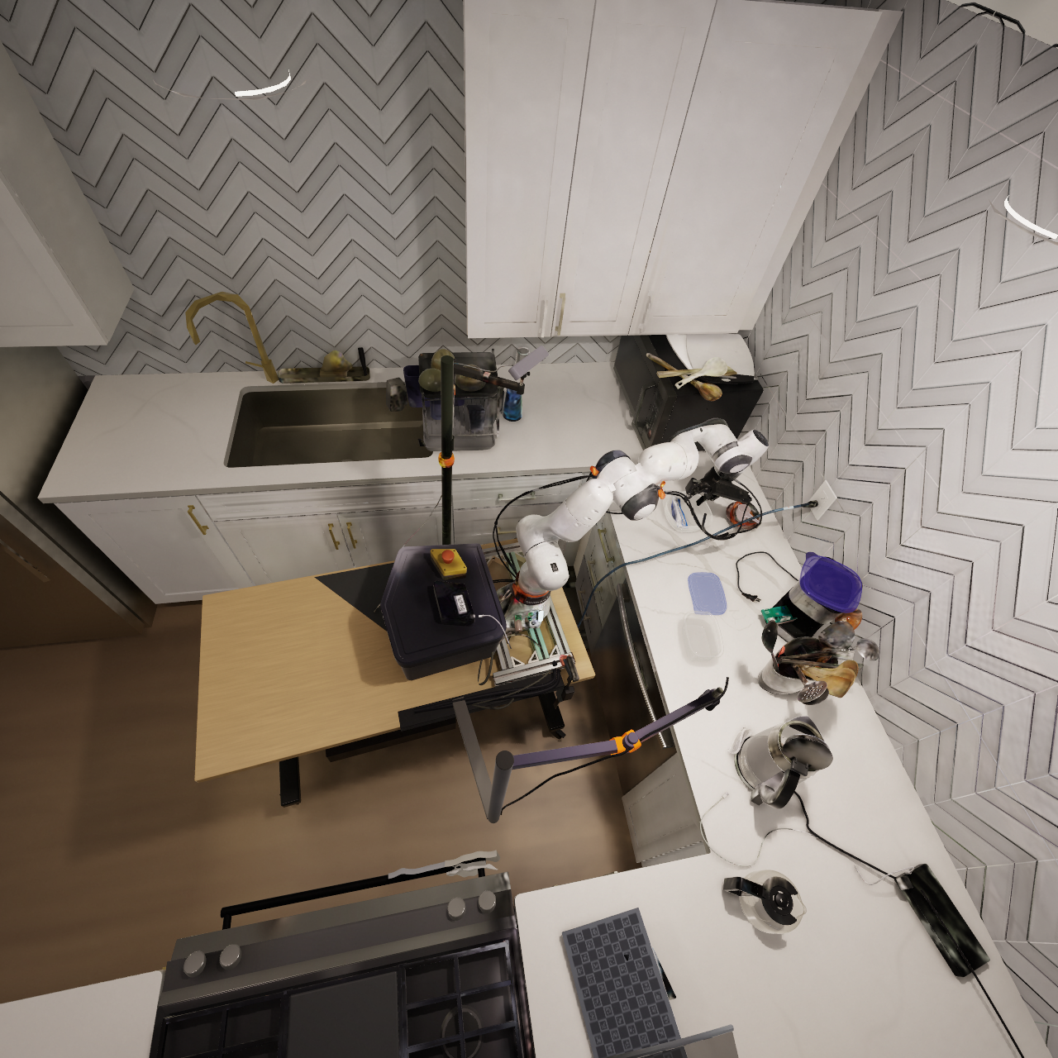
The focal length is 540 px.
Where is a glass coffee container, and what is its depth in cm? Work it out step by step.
Location: (773, 911)
Edges: (744, 915), (789, 879)
Size in the image = sqrt((789 - 744)**2 + (915 - 879)**2) = 58 px
Real size ~ 13.9 cm
Depth = focal length * real size / size in the image = 540 * 13.9 / 58 = 129.4 cm
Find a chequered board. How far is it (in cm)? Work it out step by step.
Location: (614, 992)
Edges: (577, 994), (664, 971)
Size in the image = sqrt((664 - 577)**2 + (994 - 971)**2) = 90 px
Real size ~ 19.7 cm
Depth = focal length * real size / size in the image = 540 * 19.7 / 90 = 118.2 cm
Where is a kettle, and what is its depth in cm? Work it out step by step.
Location: (769, 769)
Edges: (764, 729), (796, 785)
Size in the image = sqrt((796 - 764)**2 + (785 - 729)**2) = 64 px
Real size ~ 15.2 cm
Depth = focal length * real size / size in the image = 540 * 15.2 / 64 = 128.2 cm
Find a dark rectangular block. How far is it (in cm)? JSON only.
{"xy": [947, 935], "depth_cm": 129.3}
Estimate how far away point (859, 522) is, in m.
1.645
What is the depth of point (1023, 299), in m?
1.145
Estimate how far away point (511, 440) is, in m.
2.175
